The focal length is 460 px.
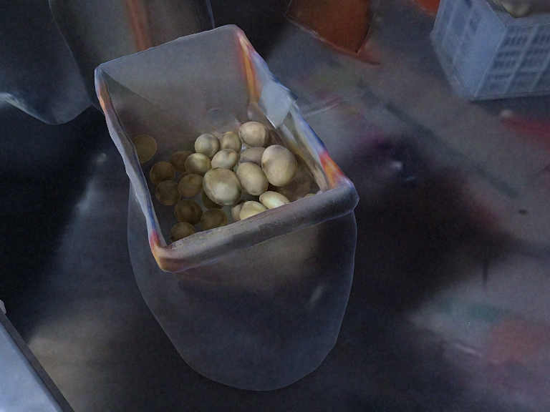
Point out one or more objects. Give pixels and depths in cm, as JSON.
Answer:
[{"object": "loose potato", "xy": [247, 174], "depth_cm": 59.5}]

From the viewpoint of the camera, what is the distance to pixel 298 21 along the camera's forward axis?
63.00 inches

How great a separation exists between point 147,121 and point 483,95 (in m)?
1.100

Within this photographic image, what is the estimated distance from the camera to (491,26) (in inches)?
49.19

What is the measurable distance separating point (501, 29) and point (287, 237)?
3.418 ft

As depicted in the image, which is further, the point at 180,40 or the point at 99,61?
the point at 99,61

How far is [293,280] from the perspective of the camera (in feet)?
1.935

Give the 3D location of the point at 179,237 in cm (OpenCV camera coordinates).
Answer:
(-12.0, 3.9, 58.4)

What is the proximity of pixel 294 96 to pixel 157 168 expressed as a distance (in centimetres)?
23.4

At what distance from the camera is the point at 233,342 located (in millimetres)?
652

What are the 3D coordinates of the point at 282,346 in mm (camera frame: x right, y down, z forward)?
(11, 201, 665)

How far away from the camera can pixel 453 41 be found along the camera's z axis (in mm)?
1427

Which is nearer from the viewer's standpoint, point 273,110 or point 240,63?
point 273,110

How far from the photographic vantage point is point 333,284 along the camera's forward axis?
644 millimetres

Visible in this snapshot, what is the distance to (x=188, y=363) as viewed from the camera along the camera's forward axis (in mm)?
880

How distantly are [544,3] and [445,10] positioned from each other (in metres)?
0.311

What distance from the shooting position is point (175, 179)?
27.18 inches

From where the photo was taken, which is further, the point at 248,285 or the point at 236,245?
the point at 248,285
